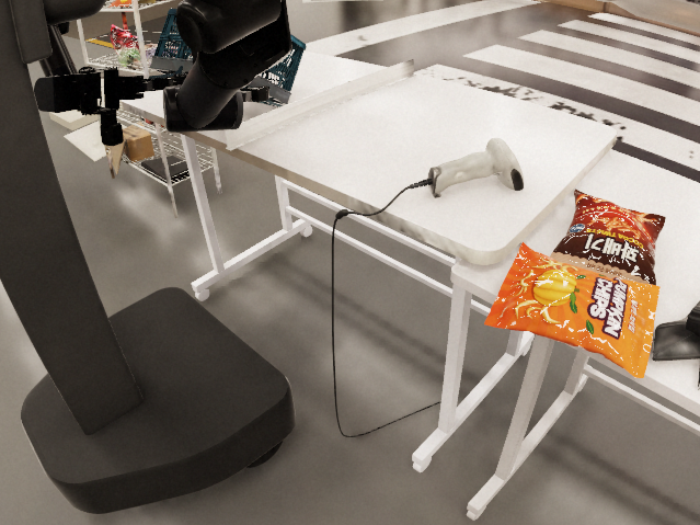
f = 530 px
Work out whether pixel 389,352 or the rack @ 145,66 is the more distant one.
rack @ 145,66
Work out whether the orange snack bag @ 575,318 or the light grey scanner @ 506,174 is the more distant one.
light grey scanner
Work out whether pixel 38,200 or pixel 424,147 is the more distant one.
pixel 424,147
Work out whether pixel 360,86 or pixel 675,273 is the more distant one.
pixel 360,86
